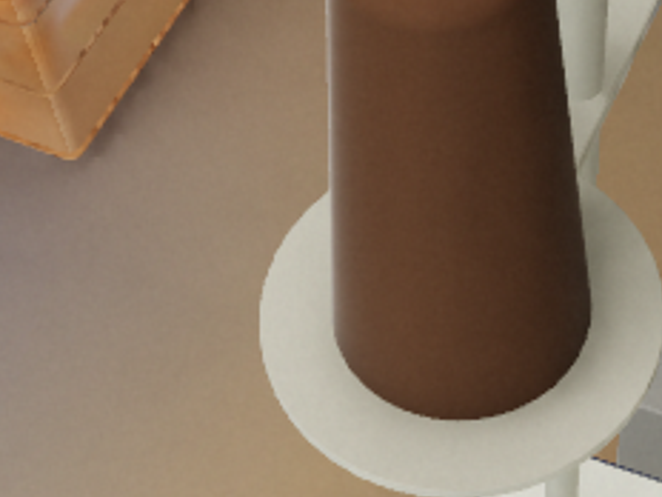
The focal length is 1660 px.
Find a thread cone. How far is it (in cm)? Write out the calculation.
Pixel: (489, 235)
Edges: (328, 141), (573, 136)
Span in the image = sqrt((573 - 328)**2 + (141 - 136)**2) = 245 px
Real span ~ 5.0 cm
Depth = focal length * real span / span in the image = 1660 * 5.0 / 245 = 33.9 cm
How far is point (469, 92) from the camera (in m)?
0.303
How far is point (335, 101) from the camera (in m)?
0.324
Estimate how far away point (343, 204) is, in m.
0.347
